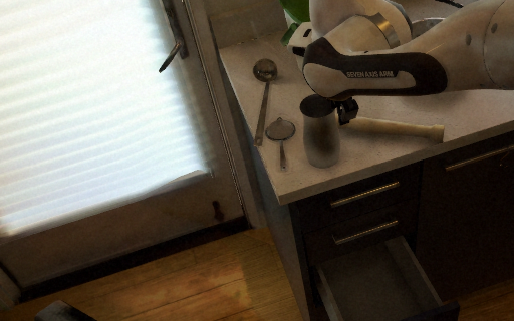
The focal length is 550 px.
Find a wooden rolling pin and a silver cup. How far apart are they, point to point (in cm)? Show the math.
Wooden rolling pin: at (412, 128), depth ≈ 127.1 cm
Silver cup: at (321, 148), depth ≈ 122.5 cm
Gap in the image plane ≈ 21.9 cm
Depth gap = 127.1 - 122.5 = 4.6 cm
Straight-line distance = sqrt(gap in the image plane^2 + depth gap^2) = sqrt(21.9^2 + 4.6^2) = 22.4 cm
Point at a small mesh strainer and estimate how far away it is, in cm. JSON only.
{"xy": [276, 131], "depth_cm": 135.8}
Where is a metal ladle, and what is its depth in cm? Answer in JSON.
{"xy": [261, 67], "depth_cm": 153.1}
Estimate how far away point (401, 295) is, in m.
1.605
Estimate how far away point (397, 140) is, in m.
1.297
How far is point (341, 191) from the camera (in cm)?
131.9
